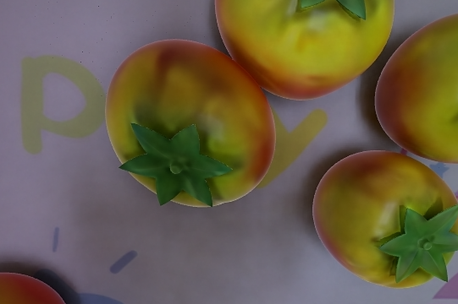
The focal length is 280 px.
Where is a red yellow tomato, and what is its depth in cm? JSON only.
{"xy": [391, 241], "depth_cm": 12.4}
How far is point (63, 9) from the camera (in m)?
0.14
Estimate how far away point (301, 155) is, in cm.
17.3
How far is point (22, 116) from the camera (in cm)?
15.2
